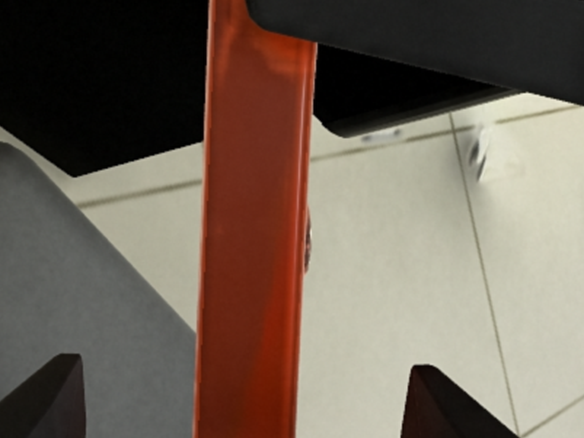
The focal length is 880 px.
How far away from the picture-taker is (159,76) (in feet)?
1.837

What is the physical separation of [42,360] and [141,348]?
6.9 cm

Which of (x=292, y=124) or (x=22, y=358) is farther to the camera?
(x=22, y=358)

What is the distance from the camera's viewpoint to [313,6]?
0.085 meters

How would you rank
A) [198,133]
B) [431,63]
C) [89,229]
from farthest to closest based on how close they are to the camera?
[198,133], [89,229], [431,63]

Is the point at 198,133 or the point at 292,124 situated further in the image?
the point at 198,133

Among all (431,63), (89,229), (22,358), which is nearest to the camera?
(431,63)

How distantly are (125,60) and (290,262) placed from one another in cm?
47.9

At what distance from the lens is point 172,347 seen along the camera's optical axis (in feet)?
1.907

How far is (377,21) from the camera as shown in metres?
0.086

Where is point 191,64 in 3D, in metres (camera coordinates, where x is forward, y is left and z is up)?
(0.535, 0.062, 0.095)

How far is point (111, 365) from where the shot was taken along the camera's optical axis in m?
0.548

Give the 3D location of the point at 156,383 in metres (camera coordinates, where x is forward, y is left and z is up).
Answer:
(0.569, 0.087, -0.105)

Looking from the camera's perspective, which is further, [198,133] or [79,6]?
[198,133]

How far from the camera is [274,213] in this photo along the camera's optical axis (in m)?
0.099

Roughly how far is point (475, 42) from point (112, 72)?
0.514 metres

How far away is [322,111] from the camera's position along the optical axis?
1.551ft

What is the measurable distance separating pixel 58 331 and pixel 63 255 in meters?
0.045

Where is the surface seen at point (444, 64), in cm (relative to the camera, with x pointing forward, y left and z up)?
(8.7, -1.5, 1.5)

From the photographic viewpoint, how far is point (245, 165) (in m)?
0.097

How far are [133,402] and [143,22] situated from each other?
0.772 feet

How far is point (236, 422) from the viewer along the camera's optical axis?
107 millimetres
